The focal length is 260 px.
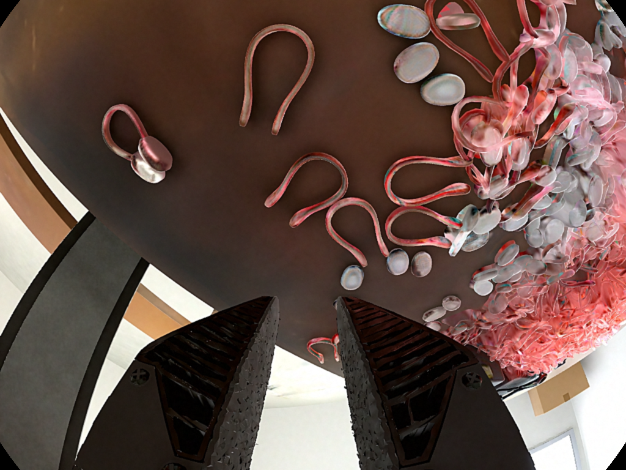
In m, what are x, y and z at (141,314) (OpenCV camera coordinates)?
(-0.540, 0.249, 0.665)

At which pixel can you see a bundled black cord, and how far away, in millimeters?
(532,382), 203 millimeters

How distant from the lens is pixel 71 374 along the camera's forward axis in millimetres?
184

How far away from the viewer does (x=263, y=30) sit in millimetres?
61

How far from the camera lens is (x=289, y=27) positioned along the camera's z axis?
0.06m

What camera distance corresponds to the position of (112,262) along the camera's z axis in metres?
0.31

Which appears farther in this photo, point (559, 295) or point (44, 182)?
point (44, 182)

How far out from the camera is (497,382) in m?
0.18

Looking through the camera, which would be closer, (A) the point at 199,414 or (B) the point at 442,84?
(A) the point at 199,414

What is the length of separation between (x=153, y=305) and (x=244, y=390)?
0.75 m

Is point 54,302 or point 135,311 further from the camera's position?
point 135,311

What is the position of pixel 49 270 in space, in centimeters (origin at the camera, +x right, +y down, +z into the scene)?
(-35.4, 4.8, 21.7)

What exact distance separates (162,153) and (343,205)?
2.97 inches

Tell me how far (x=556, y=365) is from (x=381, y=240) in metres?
0.27

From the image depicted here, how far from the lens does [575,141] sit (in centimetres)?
7.4

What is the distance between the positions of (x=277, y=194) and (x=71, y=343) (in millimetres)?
347

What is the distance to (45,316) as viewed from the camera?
187 millimetres

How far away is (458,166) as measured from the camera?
0.09 metres
